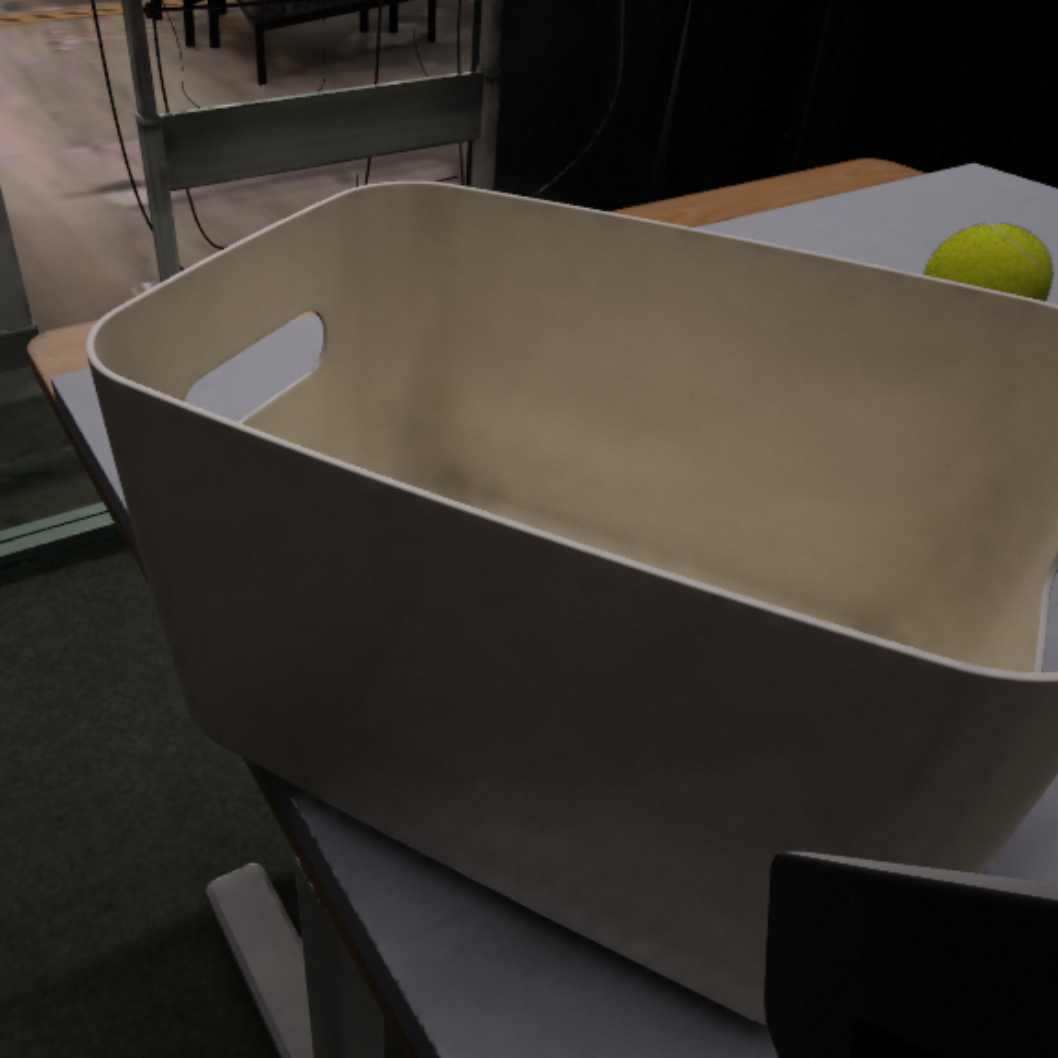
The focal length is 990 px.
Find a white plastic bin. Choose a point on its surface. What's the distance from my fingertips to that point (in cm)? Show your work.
Where the fingertips would meet: pixel (209, 951), depth ~ 8.0 cm
White plastic bin: pixel (544, 684), depth ~ 22.6 cm
Ahead = object depth - fingertip depth = 22.6 - 8.0 = 14.6 cm
Right of the fingertips ~ 4.9 cm
Down from the fingertips ~ 0.1 cm
Distance = sqrt(ahead**2 + right**2 + down**2) = sqrt(14.6**2 + 4.9**2 + 0.1**2) = 15.4 cm
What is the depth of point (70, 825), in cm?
106.0
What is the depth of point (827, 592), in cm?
37.3
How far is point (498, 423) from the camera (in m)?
0.415
